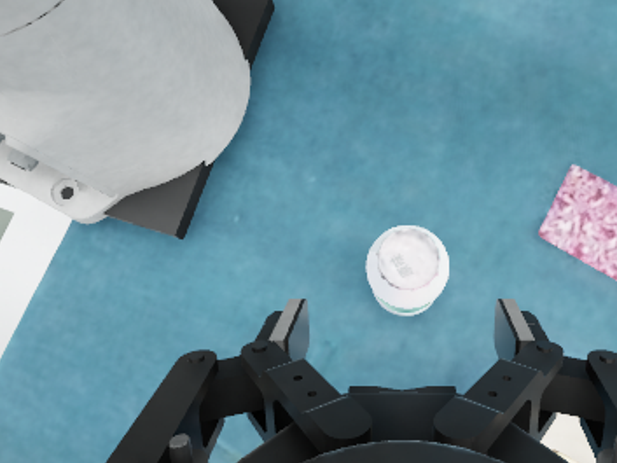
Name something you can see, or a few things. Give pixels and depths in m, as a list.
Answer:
- pink patterned card (602, 222): 0.308 m
- white bottle (392, 269): 0.216 m

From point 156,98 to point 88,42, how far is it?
0.172 ft

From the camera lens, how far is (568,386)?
0.15 meters

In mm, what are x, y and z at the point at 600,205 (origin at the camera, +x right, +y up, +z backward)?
(188, 16, -310)

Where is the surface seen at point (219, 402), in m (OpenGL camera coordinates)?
(-0.026, -0.054, -0.172)

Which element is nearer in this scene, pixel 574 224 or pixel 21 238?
pixel 574 224

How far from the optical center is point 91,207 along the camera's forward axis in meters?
0.35

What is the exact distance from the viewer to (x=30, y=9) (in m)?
0.21

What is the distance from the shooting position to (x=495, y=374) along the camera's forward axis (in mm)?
139

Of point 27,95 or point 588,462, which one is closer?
point 27,95

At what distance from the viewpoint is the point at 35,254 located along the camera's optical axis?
969 mm

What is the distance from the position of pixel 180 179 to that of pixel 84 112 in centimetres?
7.9

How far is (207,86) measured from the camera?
12.46 inches

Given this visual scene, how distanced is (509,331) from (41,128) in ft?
0.76

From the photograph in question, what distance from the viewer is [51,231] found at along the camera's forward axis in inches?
38.30

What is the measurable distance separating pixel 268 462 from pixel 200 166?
24.4cm

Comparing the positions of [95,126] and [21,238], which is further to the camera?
[21,238]

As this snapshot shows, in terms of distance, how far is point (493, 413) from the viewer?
120 mm
